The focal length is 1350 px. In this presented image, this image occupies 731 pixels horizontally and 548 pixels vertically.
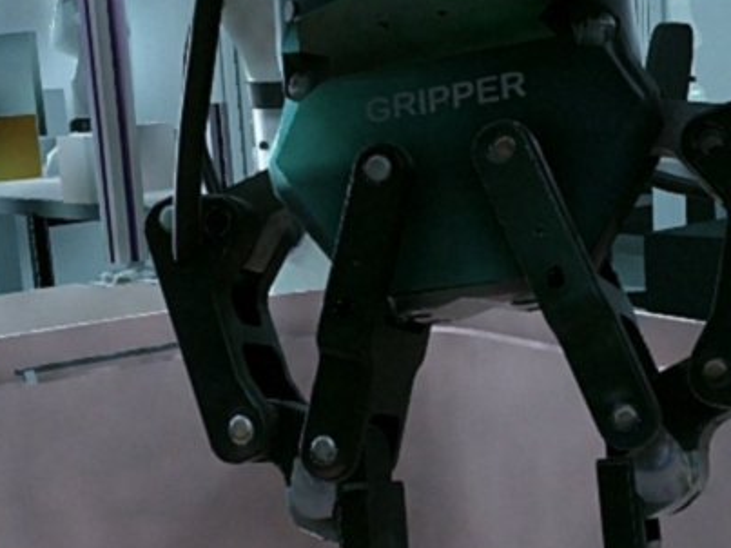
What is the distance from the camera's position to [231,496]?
18.10 inches

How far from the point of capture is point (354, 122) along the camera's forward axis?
279 mm

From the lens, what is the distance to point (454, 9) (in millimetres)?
256

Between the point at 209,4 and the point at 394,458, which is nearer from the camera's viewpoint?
the point at 209,4

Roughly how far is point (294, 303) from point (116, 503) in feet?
0.303

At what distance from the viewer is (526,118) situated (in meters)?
0.265

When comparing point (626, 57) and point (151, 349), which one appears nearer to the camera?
point (626, 57)

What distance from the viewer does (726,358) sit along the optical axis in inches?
9.48

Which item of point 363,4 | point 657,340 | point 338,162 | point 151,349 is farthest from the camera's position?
point 151,349

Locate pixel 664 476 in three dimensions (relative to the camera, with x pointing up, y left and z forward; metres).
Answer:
(-0.037, -0.055, 0.245)

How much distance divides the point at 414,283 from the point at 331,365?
0.023m

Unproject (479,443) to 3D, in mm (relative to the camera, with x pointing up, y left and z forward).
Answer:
(-58, -39, 455)

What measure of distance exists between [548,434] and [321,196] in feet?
0.565

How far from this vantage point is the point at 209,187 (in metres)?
0.417

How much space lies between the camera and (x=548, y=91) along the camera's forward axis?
264mm

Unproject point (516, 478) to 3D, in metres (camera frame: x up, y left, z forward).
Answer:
(-0.067, -0.049, 0.438)

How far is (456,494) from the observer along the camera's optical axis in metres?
0.465

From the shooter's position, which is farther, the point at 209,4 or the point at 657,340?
the point at 657,340

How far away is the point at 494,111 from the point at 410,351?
54 millimetres

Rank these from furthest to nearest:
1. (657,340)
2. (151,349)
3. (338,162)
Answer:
(151,349), (657,340), (338,162)

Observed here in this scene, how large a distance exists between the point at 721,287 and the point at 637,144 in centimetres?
3.4

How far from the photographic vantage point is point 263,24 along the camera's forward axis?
3.186 ft

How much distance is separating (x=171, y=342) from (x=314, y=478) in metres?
0.192
